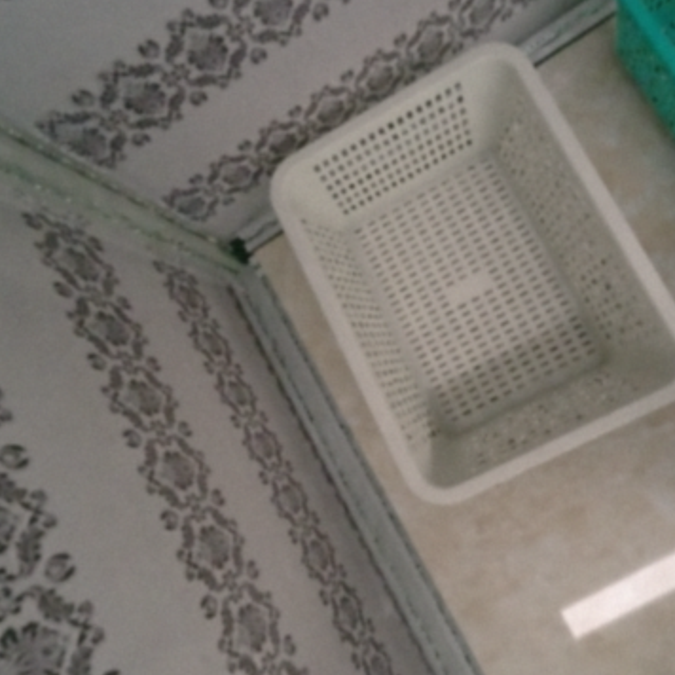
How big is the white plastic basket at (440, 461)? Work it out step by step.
Real span ≈ 35.0 cm
Edges: (392, 94), (569, 448)
Apparent span = √((569 − 392)² + (448 − 94)²) = 396 px
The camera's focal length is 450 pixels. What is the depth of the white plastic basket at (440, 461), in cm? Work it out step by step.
Distance from the camera = focal length × real span ÷ apparent span = 450 × 35.0 ÷ 396 = 39.8 cm
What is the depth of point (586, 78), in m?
0.498
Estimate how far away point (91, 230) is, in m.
0.391
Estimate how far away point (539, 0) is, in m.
0.483
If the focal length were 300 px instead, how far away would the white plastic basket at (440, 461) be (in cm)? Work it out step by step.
Distance from the camera = focal length × real span ÷ apparent span = 300 × 35.0 ÷ 396 = 26.5 cm
